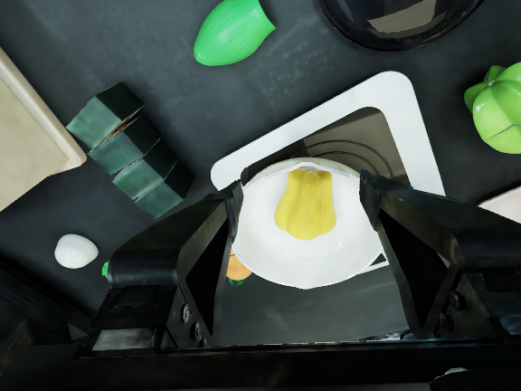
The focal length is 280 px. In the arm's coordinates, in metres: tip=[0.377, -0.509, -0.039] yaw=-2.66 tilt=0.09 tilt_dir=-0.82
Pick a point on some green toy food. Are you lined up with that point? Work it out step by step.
Green toy food: at (497, 106)
Going straight down, the gripper lands at: (297, 139)
Gap right in the image ≈ 0.127 m
Gap up in the image ≈ 0.015 m
Image right, in the arm's axes = (cos(yaw), sin(yaw)) = (cos(-2.66), sin(-2.66)) = (-0.886, -0.463)
Image up, in the arm's axes = (-sin(yaw), cos(yaw)) = (0.463, -0.886)
Move = gap right · image right + gap up · image up = 0.127 · (-0.886, -0.463) + 0.015 · (0.463, -0.886) = (-0.106, -0.072) m
Target = tip + move = (0.377, -0.509) + (-0.106, -0.072) = (0.271, -0.581) m
Length of the move = √((-0.106)² + (-0.072)²) = 0.128 m
Lined up (within 0.02 m)? 0.128 ≥ 0.02, so no
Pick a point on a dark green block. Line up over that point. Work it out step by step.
Dark green block: at (111, 154)
Going straight down, the gripper lands at: (297, 139)
Gap right in the image ≈ -0.135 m
Gap up in the image ≈ -0.003 m
Image right, in the arm's axes = (cos(yaw), sin(yaw)) = (cos(-2.66), sin(-2.66)) = (-0.886, -0.463)
Image up, in the arm's axes = (-sin(yaw), cos(yaw)) = (0.463, -0.886)
Move = gap right · image right + gap up · image up = -0.135 · (-0.886, -0.463) + (-0.003) · (0.463, -0.886) = (0.118, 0.065) m
Target = tip + move = (0.377, -0.509) + (0.118, 0.065) = (0.495, -0.444) m
Length of the move = √(0.118² + 0.065²) = 0.135 m
Lined up to begin with (within 0.02 m)? 0.135 ≥ 0.02, so no
